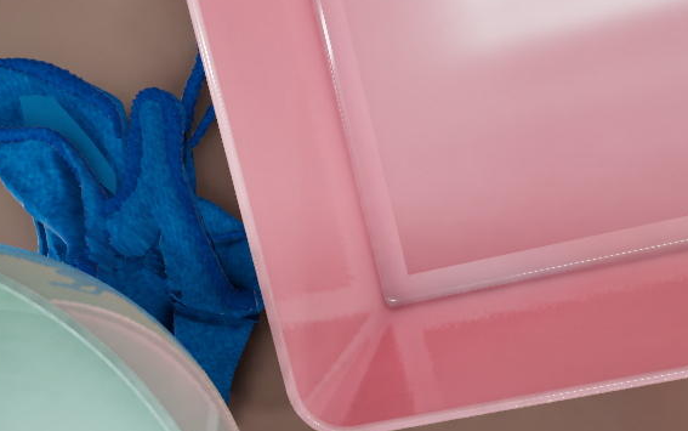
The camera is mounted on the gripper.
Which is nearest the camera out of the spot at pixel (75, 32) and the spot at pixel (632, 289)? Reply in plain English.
Of the spot at pixel (75, 32) and the spot at pixel (632, 289), the camera is closer to the spot at pixel (632, 289).
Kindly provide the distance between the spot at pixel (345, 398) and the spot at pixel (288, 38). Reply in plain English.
The distance separating the spot at pixel (345, 398) and the spot at pixel (288, 38) is roughly 0.107 m.
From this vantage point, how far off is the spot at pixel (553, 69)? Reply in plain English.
Measured from the camera, the spot at pixel (553, 69) is 0.308 m away.
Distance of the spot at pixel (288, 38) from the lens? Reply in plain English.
The distance from the camera to the spot at pixel (288, 38) is 0.286 m.
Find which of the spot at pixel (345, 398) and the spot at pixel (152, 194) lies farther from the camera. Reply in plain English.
Comparing the spot at pixel (152, 194) and the spot at pixel (345, 398), the more distant object is the spot at pixel (152, 194).
